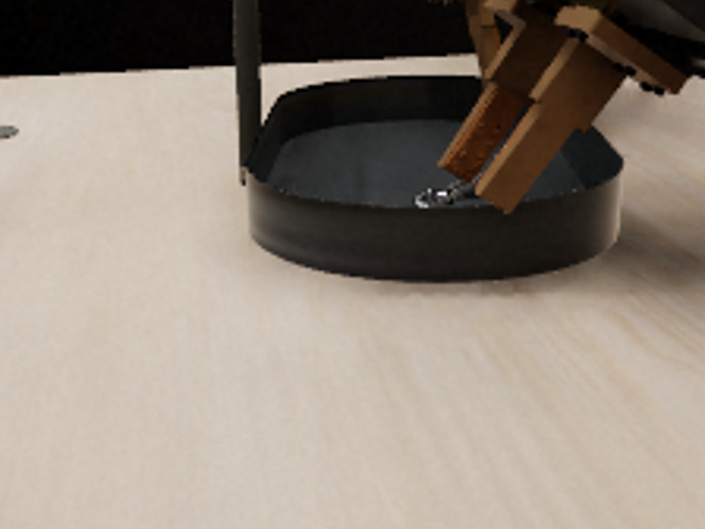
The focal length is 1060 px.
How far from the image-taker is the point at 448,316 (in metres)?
0.364

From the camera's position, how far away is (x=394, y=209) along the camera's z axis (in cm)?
38.3

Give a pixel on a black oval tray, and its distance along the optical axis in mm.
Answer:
(347, 206), 388 mm

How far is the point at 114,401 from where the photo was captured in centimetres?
30.1

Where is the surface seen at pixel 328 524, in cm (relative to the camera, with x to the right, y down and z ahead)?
(-0.6, 5.9, 24.4)

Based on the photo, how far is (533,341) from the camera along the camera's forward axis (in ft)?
1.129

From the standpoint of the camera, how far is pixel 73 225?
0.470 m

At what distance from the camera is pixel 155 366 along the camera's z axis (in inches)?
12.77

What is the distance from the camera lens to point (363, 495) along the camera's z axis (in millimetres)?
255

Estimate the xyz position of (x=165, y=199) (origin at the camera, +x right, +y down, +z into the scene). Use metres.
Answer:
(-0.092, -0.031, 0.509)

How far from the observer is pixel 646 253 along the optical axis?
0.427 metres

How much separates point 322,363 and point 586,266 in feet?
0.436
